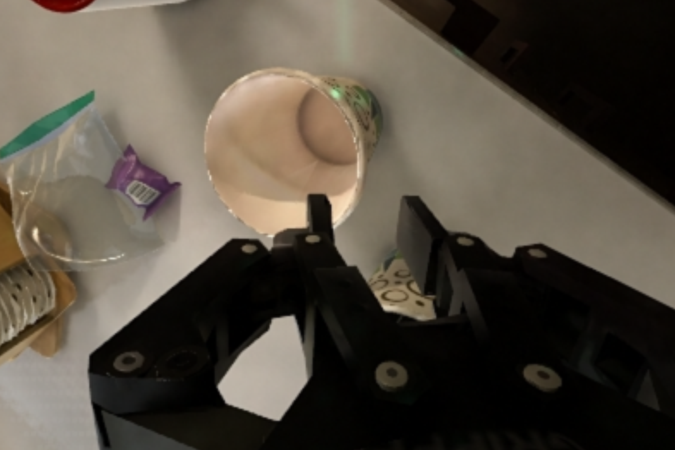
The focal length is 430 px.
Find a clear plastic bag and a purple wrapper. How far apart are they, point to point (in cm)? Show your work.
Clear plastic bag: at (90, 212), depth ~ 41.2 cm
Purple wrapper: at (153, 189), depth ~ 39.7 cm
Difference in the image plane ~ 6.8 cm
Depth difference = 41.2 - 39.7 = 1.5 cm
Total distance = sqrt(difference in the image plane**2 + depth difference**2) = sqrt(6.8**2 + 1.5**2) = 7.0 cm
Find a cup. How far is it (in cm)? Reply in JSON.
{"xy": [287, 114], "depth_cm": 30.1}
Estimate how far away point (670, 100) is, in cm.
91.7
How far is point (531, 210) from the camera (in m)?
0.29
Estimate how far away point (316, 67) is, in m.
0.31
